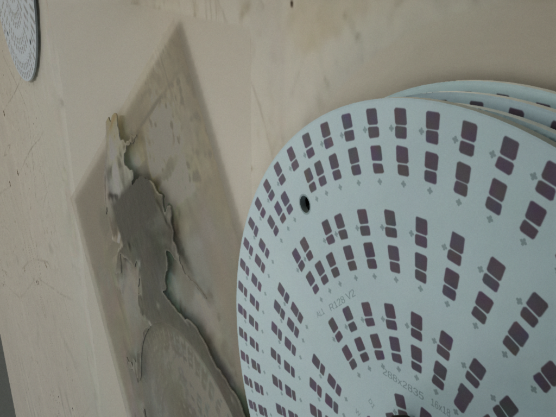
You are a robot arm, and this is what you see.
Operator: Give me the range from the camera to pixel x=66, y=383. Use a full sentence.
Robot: Pixel x=66, y=383 sits 54.1 cm from the camera.
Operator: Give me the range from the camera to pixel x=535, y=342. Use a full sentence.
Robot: Pixel x=535, y=342 sits 7.9 cm from the camera.
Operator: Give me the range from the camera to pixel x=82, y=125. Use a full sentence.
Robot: Pixel x=82, y=125 sits 32.3 cm from the camera.
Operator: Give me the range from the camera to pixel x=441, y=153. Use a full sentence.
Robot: Pixel x=441, y=153 sits 8.7 cm from the camera.
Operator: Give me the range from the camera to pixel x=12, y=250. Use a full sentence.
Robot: Pixel x=12, y=250 sits 68.8 cm from the camera.
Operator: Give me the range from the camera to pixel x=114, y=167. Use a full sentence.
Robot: Pixel x=114, y=167 sits 27.9 cm from the camera.
